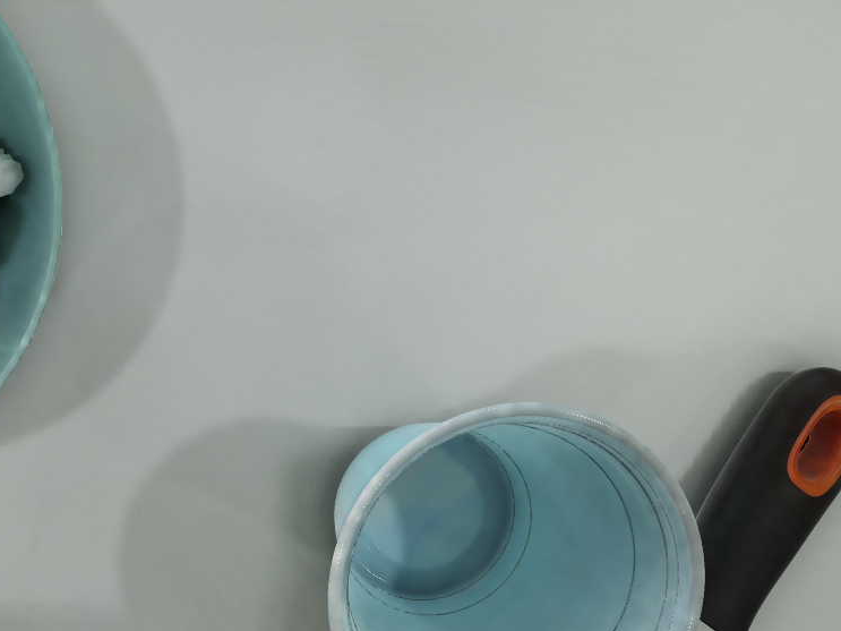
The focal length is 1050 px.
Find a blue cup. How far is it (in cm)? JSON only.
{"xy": [448, 585], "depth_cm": 37.8}
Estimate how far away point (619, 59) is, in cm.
37.1
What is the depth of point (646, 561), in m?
0.285
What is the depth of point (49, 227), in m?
0.319
